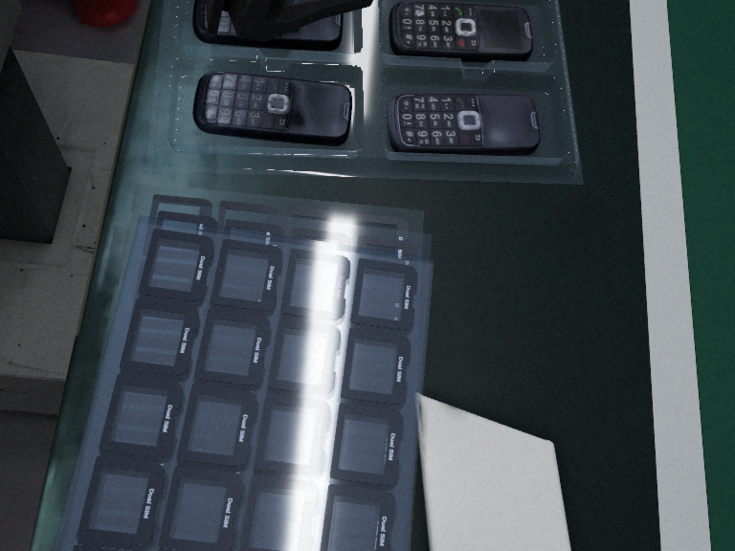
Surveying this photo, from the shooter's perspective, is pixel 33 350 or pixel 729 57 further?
pixel 33 350

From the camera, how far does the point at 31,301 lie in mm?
1132

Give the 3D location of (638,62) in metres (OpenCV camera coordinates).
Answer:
(0.236, -0.185, 0.726)

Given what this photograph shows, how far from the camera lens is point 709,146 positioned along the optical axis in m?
0.697

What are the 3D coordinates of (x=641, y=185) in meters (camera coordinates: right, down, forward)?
(0.222, -0.073, 0.675)

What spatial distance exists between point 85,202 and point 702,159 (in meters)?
0.840

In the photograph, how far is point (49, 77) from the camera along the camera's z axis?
1276mm

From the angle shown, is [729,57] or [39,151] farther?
[39,151]

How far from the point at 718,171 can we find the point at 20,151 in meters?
0.782

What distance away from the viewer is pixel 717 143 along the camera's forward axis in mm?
699

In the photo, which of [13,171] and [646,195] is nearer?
[646,195]

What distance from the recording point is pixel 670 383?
607 mm

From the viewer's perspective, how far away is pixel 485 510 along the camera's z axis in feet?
1.798

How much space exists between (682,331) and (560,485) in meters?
0.159

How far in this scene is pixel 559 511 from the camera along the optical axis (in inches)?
21.71

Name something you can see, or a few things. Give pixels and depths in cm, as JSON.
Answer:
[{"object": "black keypad phone", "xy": [438, 26], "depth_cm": 70.1}]

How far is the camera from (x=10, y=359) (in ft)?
3.603

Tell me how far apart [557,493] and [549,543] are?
0.109 feet
